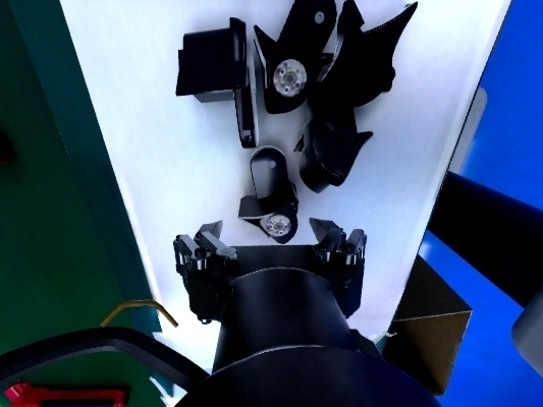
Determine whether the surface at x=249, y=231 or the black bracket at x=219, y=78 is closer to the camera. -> The black bracket at x=219, y=78 sits closer.
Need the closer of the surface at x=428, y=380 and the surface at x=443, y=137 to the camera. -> I'd say the surface at x=443, y=137.
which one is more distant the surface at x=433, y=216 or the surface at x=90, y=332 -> The surface at x=433, y=216 is more distant.
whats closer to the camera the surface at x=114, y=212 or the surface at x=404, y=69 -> Pretty sure it's the surface at x=404, y=69.
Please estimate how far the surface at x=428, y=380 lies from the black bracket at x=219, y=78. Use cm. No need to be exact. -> It comes to 116 cm.
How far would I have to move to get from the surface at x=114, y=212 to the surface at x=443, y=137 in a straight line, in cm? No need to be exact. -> That's roughly 42 cm.
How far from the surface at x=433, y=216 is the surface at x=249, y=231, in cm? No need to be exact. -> About 39 cm.
